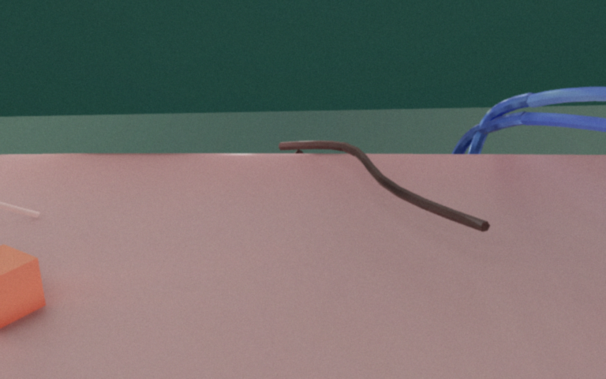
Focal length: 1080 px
the surface at (147, 277) to the surface at (85, 362) straight line: 6.2 cm
the surface at (65, 185) to the surface at (177, 236) straight line: 8.7 cm
the surface at (468, 343) to the surface at (548, 206) straight line: 11.9 cm
distance to the surface at (177, 236) minus distance to the surface at (85, 362): 8.9 cm
closer to viewer the surface at (548, 206) vs the surface at (468, 343): the surface at (468, 343)
